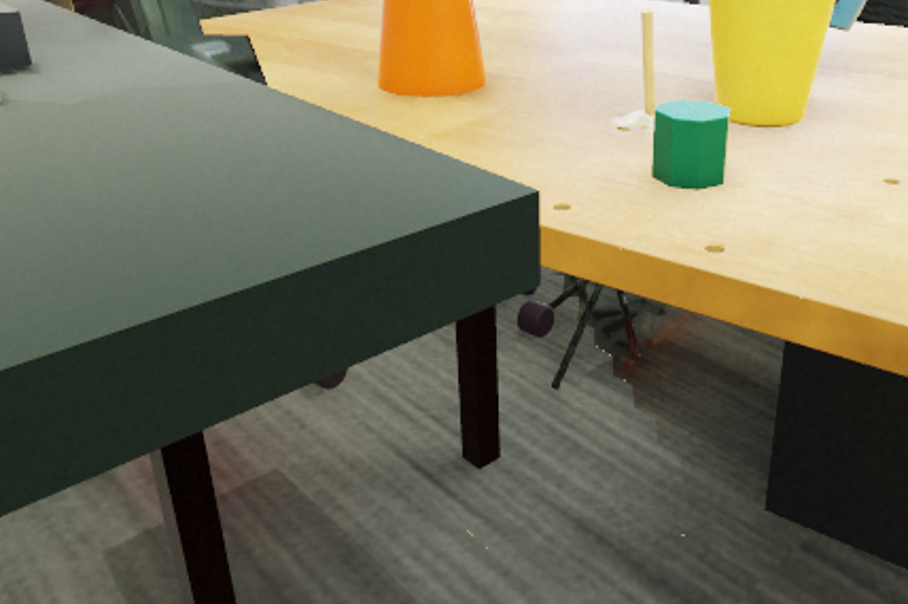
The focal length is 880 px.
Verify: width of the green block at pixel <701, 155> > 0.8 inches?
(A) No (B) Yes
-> B
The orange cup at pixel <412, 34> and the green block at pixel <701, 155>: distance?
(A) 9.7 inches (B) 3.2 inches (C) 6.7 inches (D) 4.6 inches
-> A
